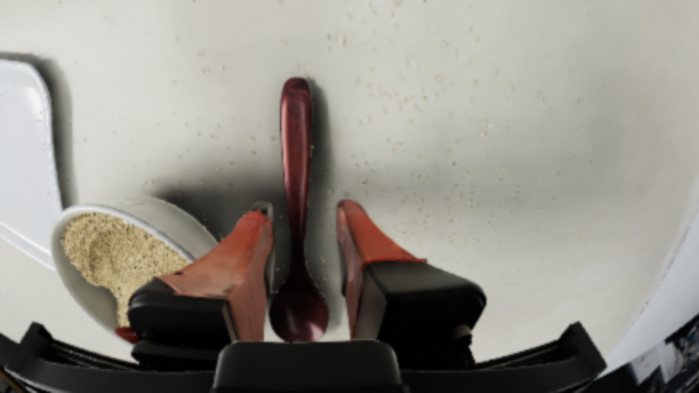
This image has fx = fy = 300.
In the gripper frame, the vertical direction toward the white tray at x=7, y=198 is down.
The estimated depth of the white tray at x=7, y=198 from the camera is 191 mm.
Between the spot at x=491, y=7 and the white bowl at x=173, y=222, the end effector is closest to the white bowl.
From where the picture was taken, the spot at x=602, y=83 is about 111 mm away.
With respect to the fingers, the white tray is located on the left.
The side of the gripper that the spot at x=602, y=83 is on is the right.
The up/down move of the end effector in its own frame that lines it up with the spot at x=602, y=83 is 73 mm up.
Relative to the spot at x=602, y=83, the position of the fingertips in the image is lower.
